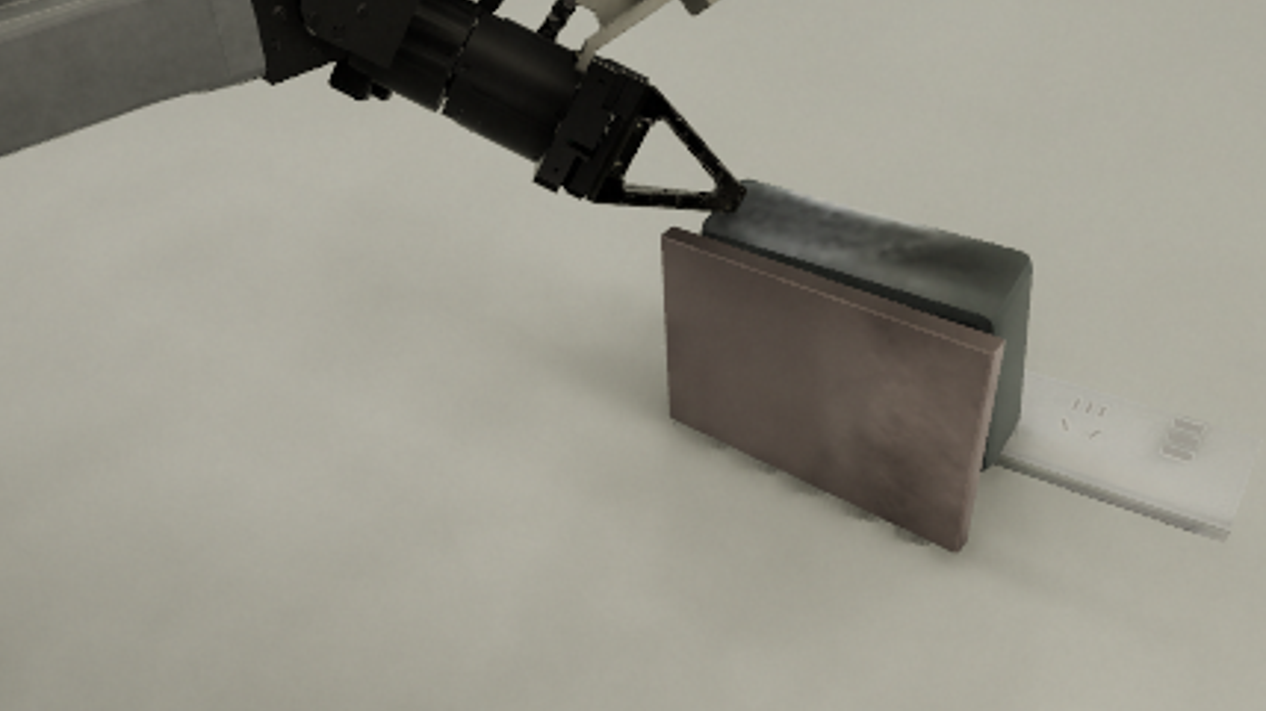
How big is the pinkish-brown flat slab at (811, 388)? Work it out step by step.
Actual size ≈ 17.5 cm
Edge pixels: (667, 339), (985, 448)
Size in pixels = √((985 - 667)² + (448 - 339)²) = 336 px
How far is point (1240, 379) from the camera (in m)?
0.55
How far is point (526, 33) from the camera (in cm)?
51.2
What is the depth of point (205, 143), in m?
1.01
